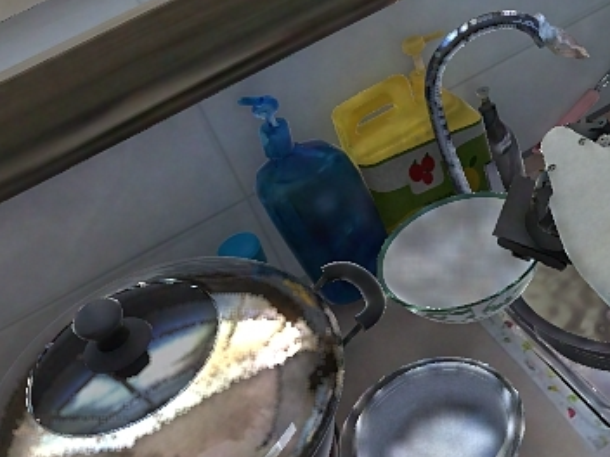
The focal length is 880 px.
Depth comparison between the surface at (399, 447) and the large steel domed lid at (236, 364): which is farther? Answer in a sentence.
It would be the surface at (399, 447).
For this photo, is the surface at (603, 120) or the surface at (392, 179) closer to the camera? Answer in a sentence.
I'd say the surface at (603, 120).
how far between the surface at (603, 120) and the large steel domed lid at (236, 364)
No need to be exact. Tell me briefly.
Close to 35 cm.
distance the surface at (399, 447) and the surface at (389, 173)
No need to be exact. Tell me briefly.
Straight line: 32 cm.
